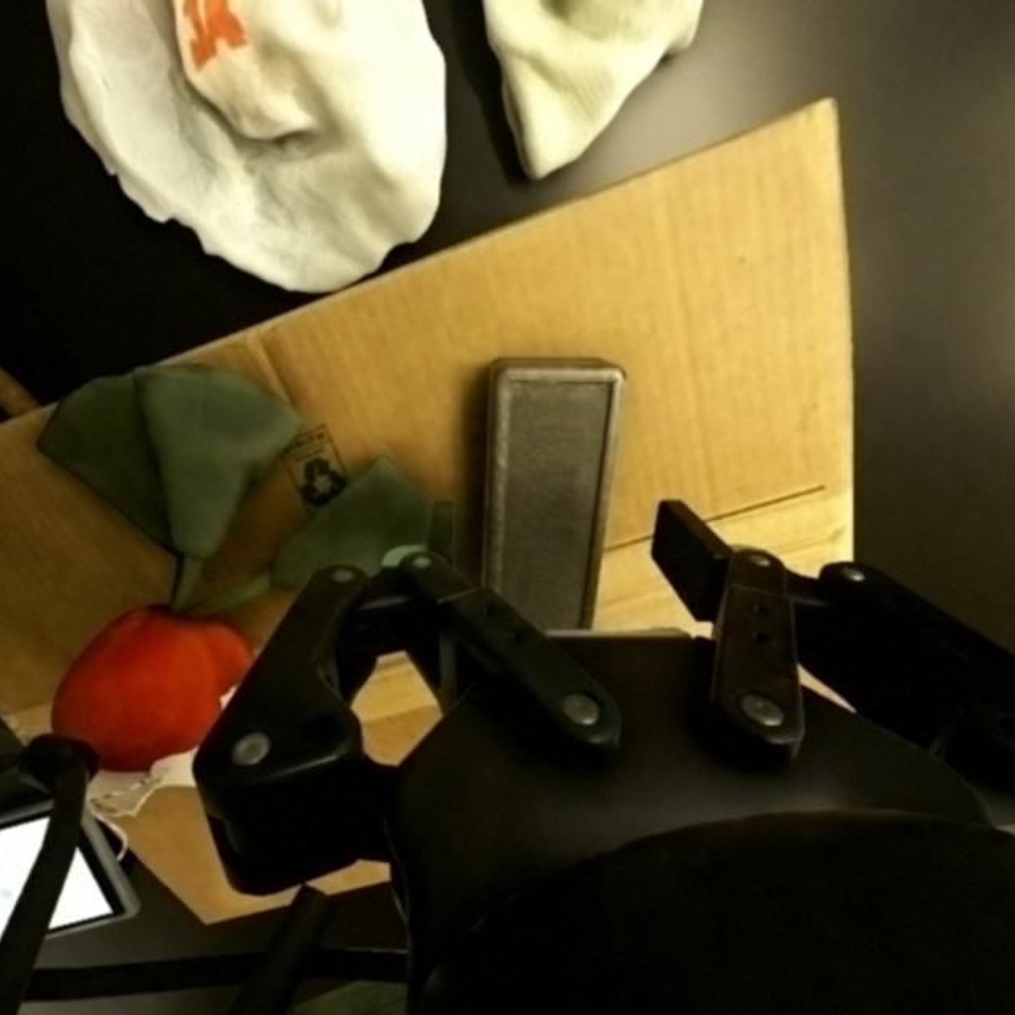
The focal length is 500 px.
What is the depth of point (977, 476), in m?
0.522
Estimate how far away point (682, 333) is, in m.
0.206
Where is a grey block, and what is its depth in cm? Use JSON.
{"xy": [538, 490], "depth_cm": 20.3}
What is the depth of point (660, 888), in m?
0.037
